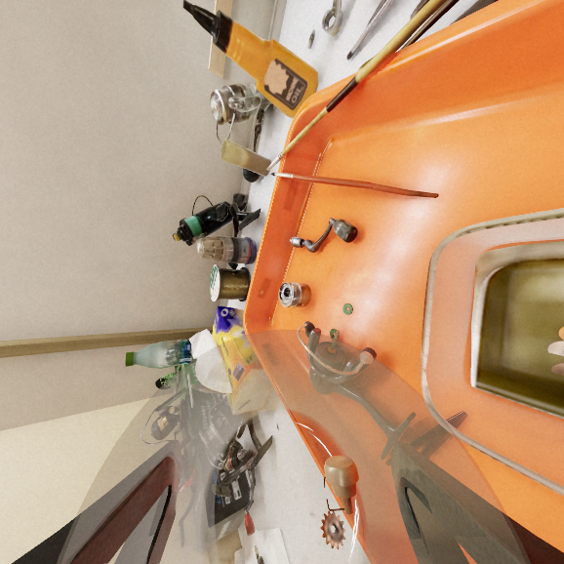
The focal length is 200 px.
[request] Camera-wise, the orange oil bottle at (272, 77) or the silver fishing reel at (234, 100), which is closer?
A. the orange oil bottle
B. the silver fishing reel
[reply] A
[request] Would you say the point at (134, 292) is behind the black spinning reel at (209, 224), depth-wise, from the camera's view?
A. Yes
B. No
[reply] A
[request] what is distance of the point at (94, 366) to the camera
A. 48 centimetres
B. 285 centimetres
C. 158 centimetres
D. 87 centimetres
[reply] A
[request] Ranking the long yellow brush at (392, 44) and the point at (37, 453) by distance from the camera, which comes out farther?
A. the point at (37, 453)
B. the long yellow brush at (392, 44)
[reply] A
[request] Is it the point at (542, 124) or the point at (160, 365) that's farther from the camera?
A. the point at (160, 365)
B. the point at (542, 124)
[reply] A
